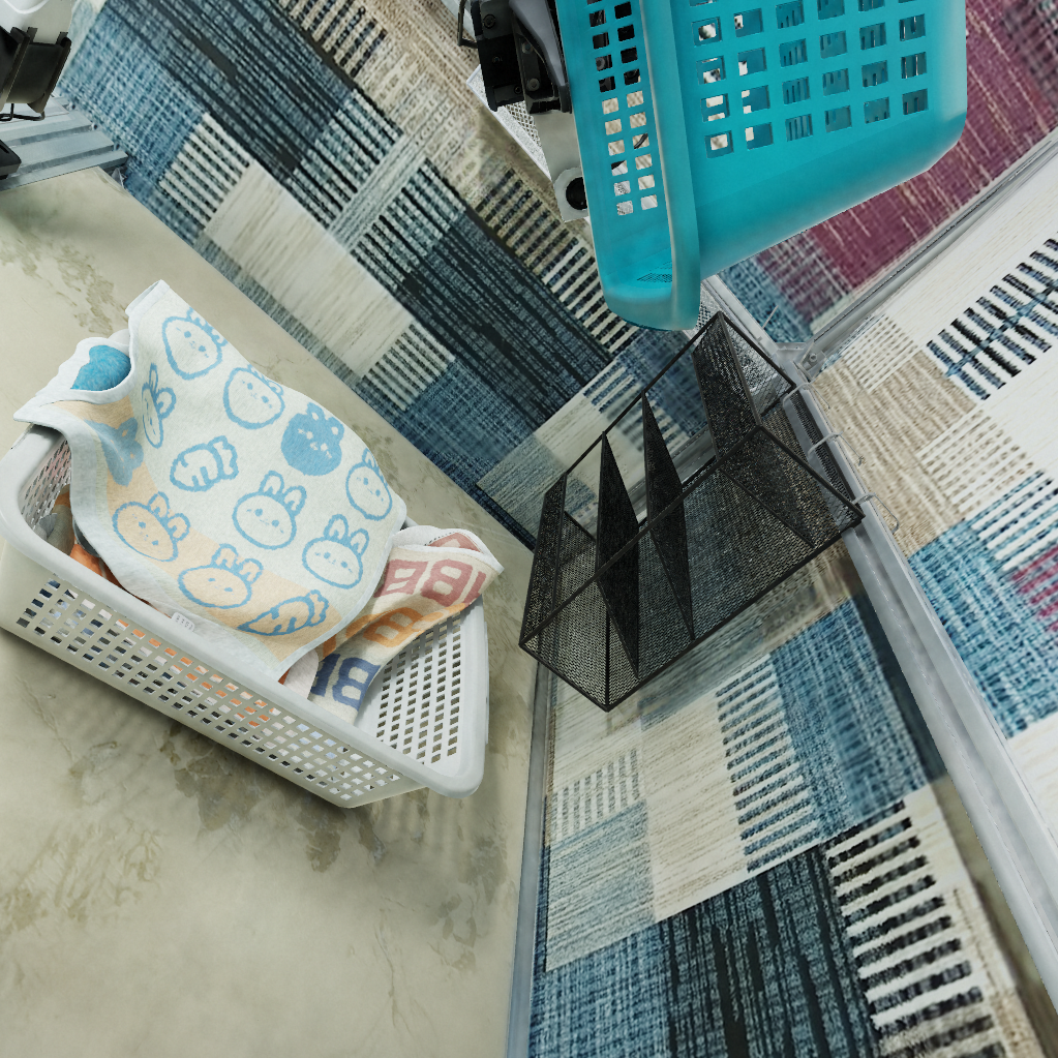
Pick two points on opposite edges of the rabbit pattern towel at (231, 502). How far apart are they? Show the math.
True size: about 26.1 cm
Endpoints: (59, 368), (364, 607)
Size in the image = sqrt((364 - 59)^2 + (607 - 368)^2) = 387 px
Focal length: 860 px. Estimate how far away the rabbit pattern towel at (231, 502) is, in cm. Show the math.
Distance = focal length * true size / size in the image = 860 * 26.1 / 387 = 58.0 cm
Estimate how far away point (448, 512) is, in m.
1.049
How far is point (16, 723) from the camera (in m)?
0.495
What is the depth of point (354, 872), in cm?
60.7
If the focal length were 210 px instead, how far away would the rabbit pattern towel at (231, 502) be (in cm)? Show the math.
Distance = focal length * true size / size in the image = 210 * 26.1 / 387 = 14.2 cm
